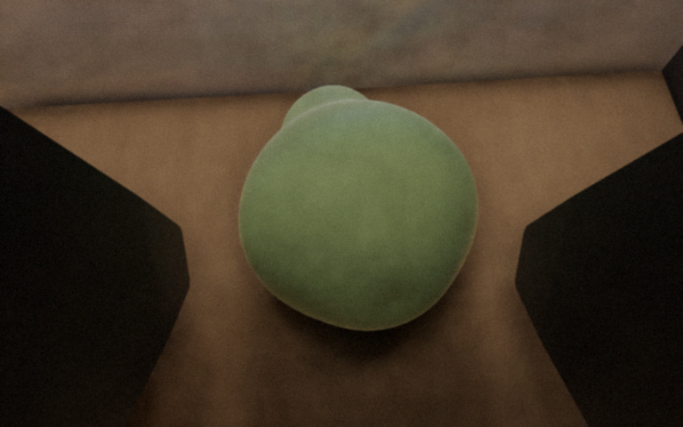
Camera-to-pixel (225, 297) range?
Somewhere near 4.3 in.
How far is the green pear at (370, 185) from where the picture was taken?
That's 3.0 in.
What's the z-distance of pixel (322, 223) from the camera?
Approximately 3.0 in.
Camera-to-pixel (593, 226) range?
Maybe 2.6 in.
How far apart are the green pear at (370, 185) and pixel (585, 186) in real space, point to point?
Straight line: 2.6 in.
